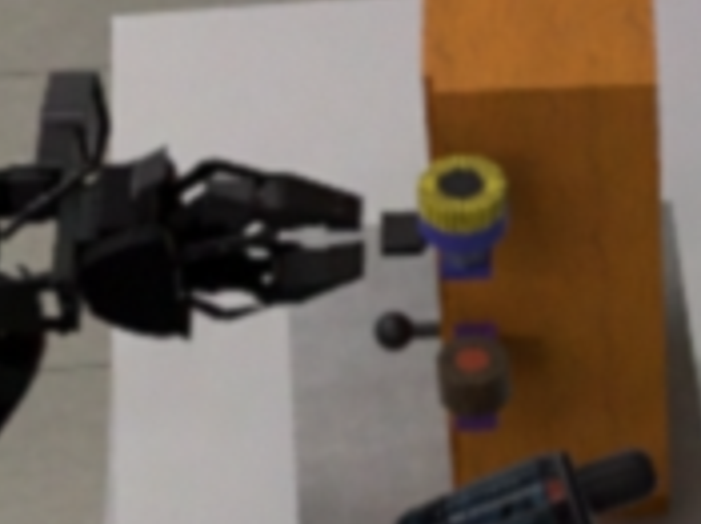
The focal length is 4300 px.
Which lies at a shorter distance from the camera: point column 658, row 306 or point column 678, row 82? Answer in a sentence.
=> When point column 658, row 306 and point column 678, row 82 are compared by distance to the camera, the closer is point column 658, row 306.
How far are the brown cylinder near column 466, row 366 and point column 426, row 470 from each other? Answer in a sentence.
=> The estimated distance from point column 426, row 470 to the brown cylinder near column 466, row 366 is 0.22 m.
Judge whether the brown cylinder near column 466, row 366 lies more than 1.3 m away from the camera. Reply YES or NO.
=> YES
